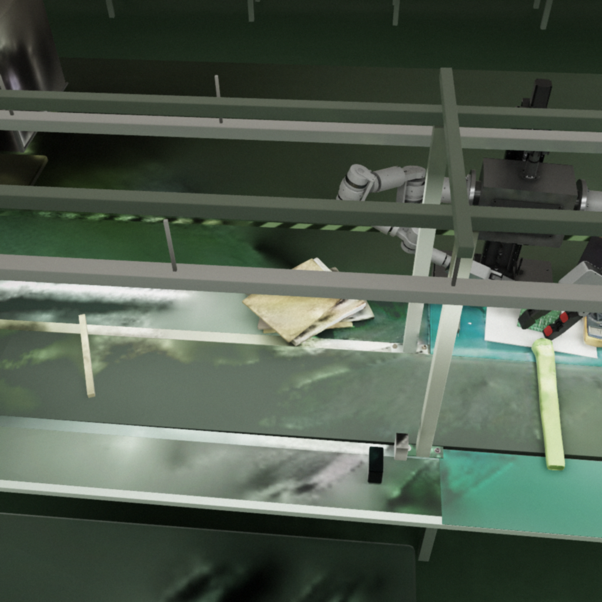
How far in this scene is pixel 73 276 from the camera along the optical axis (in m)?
1.538

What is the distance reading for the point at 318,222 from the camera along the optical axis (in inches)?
58.85

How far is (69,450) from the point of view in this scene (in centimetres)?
213.4

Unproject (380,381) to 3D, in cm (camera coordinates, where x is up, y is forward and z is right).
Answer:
(-26.6, 230.2, 26.0)

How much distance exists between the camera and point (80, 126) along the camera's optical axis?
1.968m

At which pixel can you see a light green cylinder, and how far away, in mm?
(546, 407), 2181 mm

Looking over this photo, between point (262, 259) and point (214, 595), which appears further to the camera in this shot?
point (262, 259)

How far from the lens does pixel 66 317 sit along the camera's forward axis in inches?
99.35

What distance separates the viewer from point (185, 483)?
6.729 ft

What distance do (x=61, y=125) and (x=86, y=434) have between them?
0.930m

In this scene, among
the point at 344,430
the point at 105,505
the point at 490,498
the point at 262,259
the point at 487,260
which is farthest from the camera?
the point at 262,259

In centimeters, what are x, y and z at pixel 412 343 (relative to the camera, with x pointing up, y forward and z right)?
(-14.3, 234.8, 37.5)

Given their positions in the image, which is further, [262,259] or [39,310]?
[262,259]

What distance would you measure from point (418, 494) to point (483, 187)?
42.94 inches

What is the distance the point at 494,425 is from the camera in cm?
217.9

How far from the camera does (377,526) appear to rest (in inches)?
107.43

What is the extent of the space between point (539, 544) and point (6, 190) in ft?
7.392

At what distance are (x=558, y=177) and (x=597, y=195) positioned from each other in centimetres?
15.3
